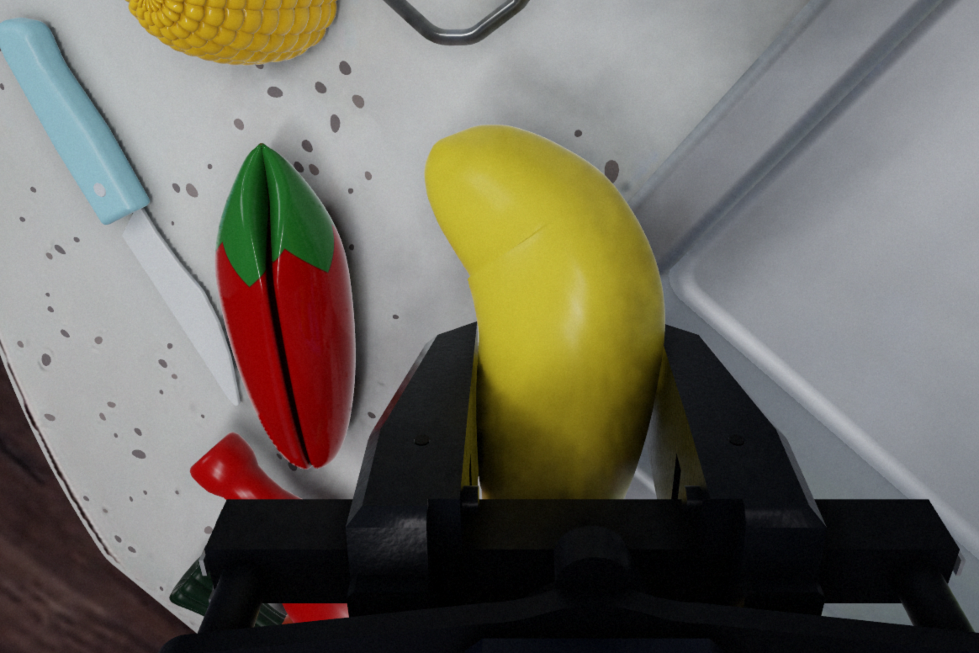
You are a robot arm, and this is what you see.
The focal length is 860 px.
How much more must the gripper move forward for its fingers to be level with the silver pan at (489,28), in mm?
22

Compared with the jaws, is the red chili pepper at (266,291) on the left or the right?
left

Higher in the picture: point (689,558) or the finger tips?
The finger tips.

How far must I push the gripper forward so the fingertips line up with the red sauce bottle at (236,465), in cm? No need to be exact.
5

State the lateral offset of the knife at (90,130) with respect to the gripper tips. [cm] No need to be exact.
left by 11

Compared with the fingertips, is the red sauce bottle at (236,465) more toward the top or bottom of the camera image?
Bottom.

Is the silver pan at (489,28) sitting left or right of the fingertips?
left

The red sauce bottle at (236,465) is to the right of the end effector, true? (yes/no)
No.

